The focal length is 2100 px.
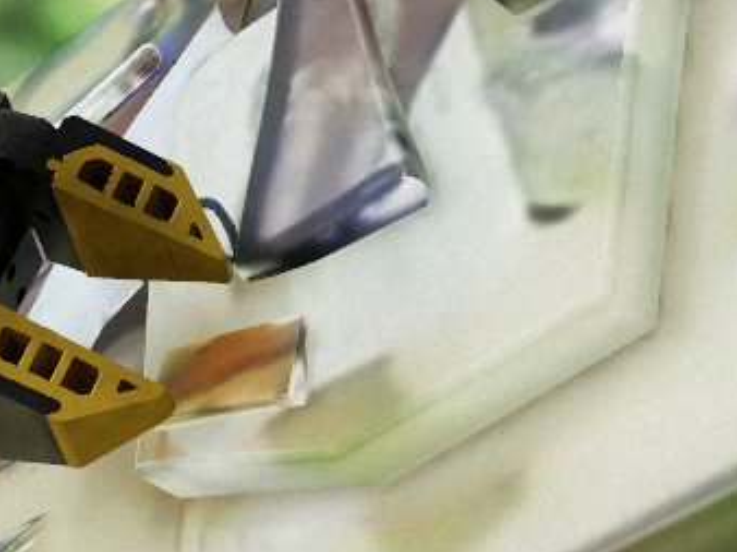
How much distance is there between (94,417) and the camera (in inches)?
25.18

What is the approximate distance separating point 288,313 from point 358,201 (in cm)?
4.4

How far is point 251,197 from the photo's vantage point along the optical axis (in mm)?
722

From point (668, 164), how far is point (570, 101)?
0.038 metres

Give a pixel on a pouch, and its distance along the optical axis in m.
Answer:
(306, 156), 0.710 m

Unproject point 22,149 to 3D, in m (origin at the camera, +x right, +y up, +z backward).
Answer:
(-0.110, 0.040, -0.665)

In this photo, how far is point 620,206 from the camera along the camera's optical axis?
0.601m

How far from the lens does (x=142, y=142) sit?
831 millimetres

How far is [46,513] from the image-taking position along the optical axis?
0.750 metres

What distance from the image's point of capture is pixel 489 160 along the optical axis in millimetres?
652

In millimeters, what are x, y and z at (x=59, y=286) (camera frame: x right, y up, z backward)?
(-122, -4, -829)

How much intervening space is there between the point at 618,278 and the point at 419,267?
0.079m

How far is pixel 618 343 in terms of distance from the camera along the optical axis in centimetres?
59.3

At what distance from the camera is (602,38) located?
0.649 meters

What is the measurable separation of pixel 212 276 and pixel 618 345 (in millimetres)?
149
